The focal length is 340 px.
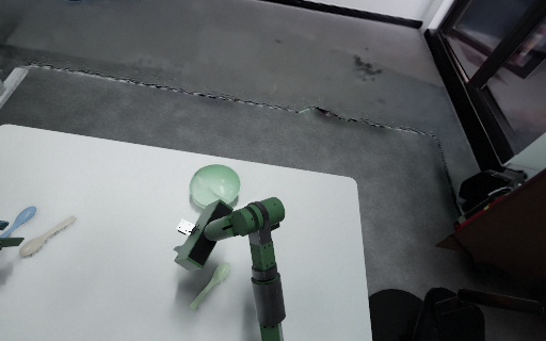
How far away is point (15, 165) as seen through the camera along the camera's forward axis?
1.023 meters

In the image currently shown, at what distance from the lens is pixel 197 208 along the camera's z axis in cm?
104.9

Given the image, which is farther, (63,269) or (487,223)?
(487,223)

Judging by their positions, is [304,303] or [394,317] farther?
[394,317]

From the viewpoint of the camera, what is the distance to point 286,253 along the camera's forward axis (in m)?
1.018

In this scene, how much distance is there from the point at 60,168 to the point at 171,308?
562 mm

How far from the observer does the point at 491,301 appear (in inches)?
43.87

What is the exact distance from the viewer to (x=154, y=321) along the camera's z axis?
2.813ft

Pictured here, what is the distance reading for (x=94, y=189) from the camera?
3.363 ft

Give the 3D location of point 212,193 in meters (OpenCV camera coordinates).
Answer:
(-0.194, 0.074, 1.078)

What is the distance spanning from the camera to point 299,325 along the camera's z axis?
0.911 m

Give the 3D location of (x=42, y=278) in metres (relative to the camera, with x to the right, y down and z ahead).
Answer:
(-0.596, 0.279, 0.867)

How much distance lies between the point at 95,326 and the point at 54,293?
139 millimetres

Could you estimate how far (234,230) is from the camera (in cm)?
64.5

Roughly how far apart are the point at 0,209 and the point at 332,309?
3.202 feet

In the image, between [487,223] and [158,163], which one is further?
[487,223]

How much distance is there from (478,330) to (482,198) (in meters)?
1.016
